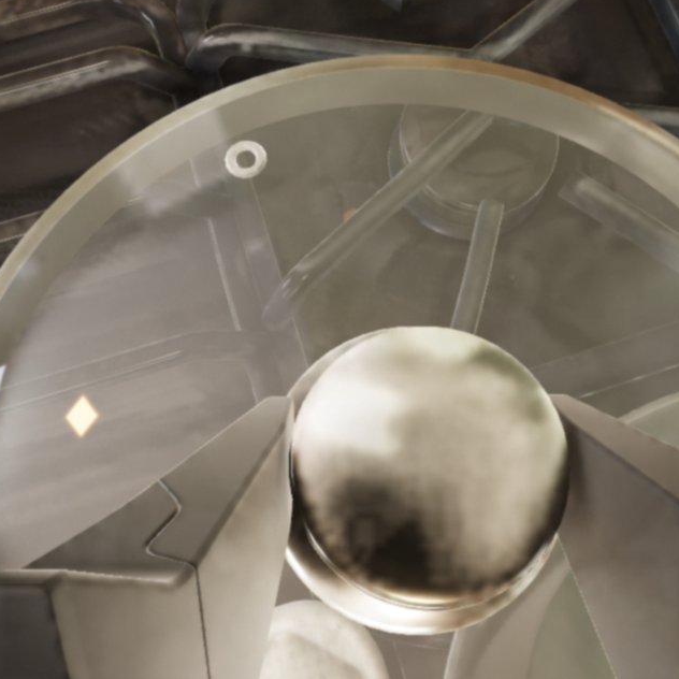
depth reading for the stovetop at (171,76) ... 10.8 inches
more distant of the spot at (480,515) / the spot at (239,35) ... the spot at (239,35)
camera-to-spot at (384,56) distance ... 6.1 inches
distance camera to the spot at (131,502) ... 2.8 inches
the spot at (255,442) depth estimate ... 3.5 inches
